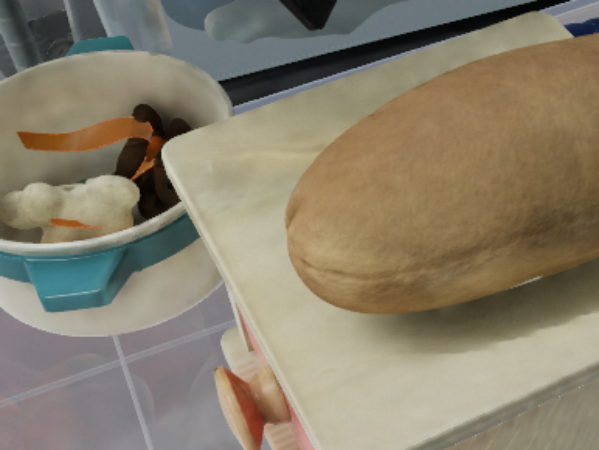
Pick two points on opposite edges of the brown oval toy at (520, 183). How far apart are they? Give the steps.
Physical size ≈ 6.0 cm
Edge pixels: (479, 59), (551, 274)
Size in the image = √((551 - 479)² + (274 - 59)²) = 227 px
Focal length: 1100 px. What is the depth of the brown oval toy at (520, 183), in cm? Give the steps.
Distance = focal length · physical size / size in the image = 1100 · 6.0 / 227 = 29.1 cm
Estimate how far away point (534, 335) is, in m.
0.308
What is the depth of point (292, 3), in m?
0.444
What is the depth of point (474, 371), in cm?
30.1
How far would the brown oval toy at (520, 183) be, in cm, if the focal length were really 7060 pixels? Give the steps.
Distance = focal length · physical size / size in the image = 7060 · 6.0 / 227 = 186.6 cm
